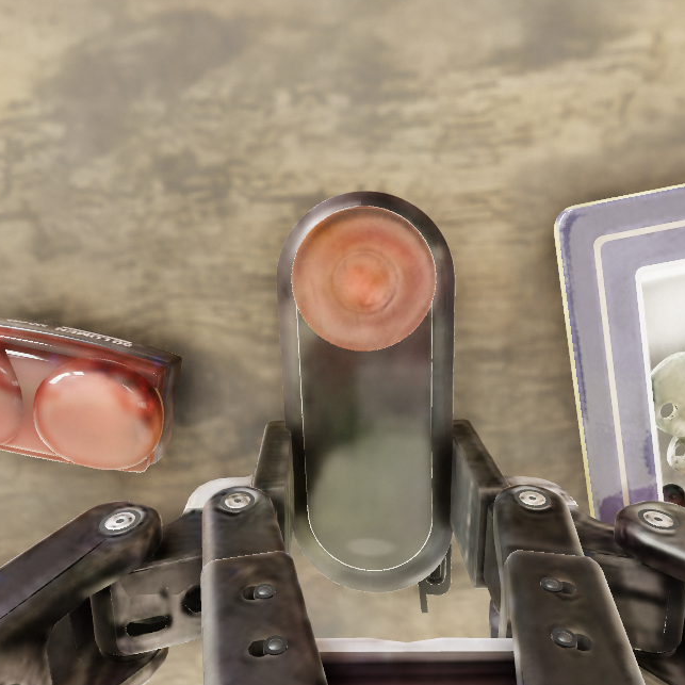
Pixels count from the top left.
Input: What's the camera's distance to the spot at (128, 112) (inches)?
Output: 6.2 inches
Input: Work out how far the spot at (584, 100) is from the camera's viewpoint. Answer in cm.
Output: 15.6 centimeters
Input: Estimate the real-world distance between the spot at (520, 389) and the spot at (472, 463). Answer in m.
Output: 0.065 meters
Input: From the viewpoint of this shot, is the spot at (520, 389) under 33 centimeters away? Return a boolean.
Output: True
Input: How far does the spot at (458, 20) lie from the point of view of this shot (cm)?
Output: 15.2 centimeters
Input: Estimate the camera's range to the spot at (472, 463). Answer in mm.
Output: 119 millimeters
